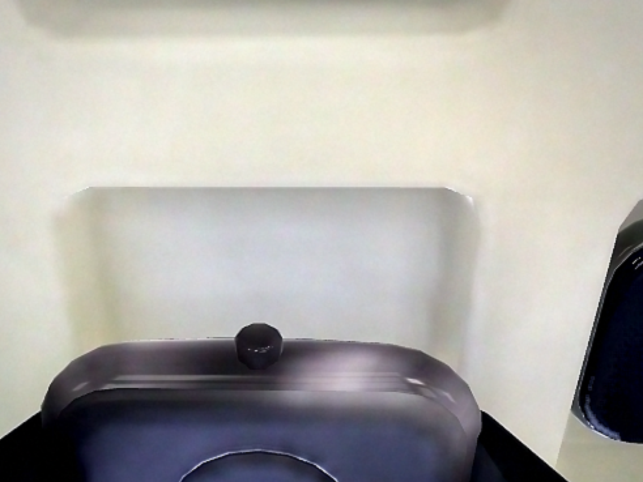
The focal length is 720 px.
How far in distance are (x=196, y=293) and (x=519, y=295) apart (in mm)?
49

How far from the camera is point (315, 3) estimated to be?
91mm

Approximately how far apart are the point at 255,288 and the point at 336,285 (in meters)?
0.013

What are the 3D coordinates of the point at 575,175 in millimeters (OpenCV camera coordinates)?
(31, -8, 90)

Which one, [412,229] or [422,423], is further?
[412,229]

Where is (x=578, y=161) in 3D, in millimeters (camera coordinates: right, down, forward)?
(31, -10, 89)

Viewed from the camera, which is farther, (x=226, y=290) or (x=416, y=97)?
(x=226, y=290)

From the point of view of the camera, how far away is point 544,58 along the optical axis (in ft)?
0.272

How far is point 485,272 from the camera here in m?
0.096

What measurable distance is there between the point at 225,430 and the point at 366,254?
42 millimetres

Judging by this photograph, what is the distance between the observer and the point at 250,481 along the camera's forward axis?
0.079m

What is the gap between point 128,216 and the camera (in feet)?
0.347

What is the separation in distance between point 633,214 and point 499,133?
0.032m

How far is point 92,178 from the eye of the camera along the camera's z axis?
0.293 ft

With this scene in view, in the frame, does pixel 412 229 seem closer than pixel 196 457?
No

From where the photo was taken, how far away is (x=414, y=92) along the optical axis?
8.4 centimetres

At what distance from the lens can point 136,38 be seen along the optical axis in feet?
0.268

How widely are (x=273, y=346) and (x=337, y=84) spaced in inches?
1.24

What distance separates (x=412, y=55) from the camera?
0.271 ft

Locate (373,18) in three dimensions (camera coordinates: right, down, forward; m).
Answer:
(0.006, -0.026, 0.086)

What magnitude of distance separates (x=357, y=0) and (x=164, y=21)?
0.024 metres
